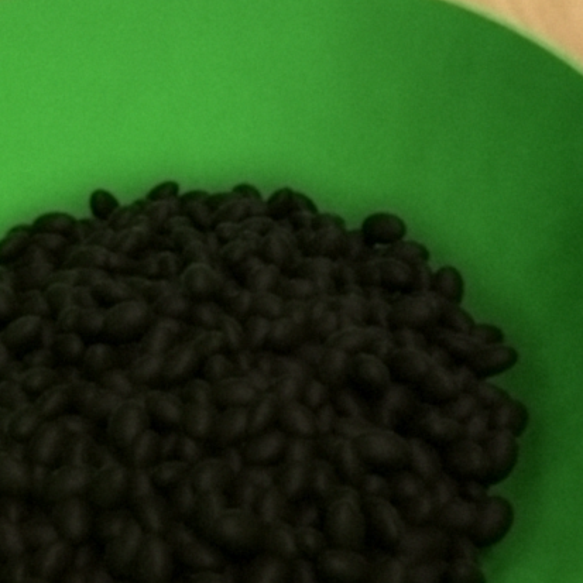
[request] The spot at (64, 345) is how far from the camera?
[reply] Approximately 7.1 inches.
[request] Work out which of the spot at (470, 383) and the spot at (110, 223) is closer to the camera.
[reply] Pretty sure it's the spot at (470, 383).
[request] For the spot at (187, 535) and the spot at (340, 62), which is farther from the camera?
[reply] It's the spot at (340, 62).
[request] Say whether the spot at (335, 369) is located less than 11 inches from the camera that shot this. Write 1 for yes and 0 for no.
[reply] 1
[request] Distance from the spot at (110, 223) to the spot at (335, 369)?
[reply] Roughly 2.5 inches in a straight line.
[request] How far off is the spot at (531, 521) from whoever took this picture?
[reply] Approximately 6.4 inches.
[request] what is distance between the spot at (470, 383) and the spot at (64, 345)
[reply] Somewhere around 2.9 inches.
